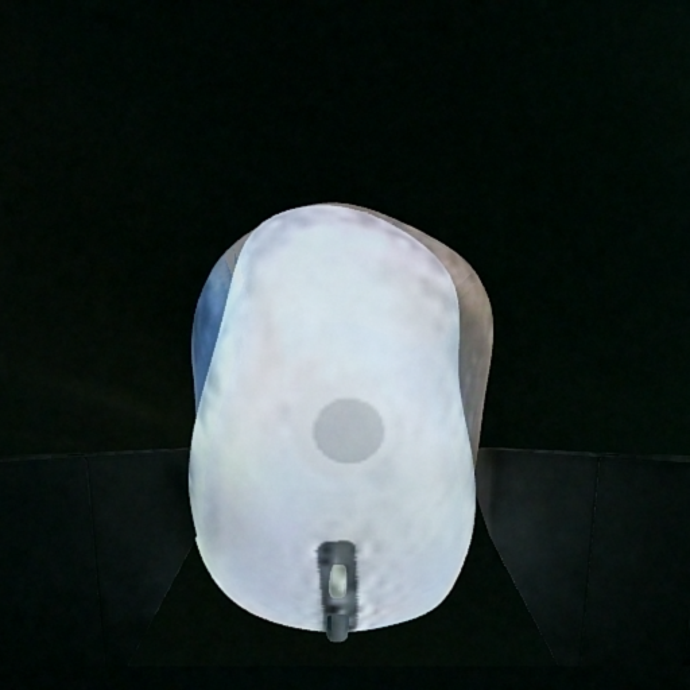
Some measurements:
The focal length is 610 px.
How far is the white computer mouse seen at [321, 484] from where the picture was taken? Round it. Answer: about 4 inches
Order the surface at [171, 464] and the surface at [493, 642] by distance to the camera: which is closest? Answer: the surface at [171, 464]
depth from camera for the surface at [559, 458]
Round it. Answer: about 4 inches
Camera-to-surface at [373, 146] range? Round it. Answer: about 6 inches
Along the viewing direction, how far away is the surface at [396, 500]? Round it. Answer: about 4 inches
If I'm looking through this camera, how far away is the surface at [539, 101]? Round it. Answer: about 6 inches
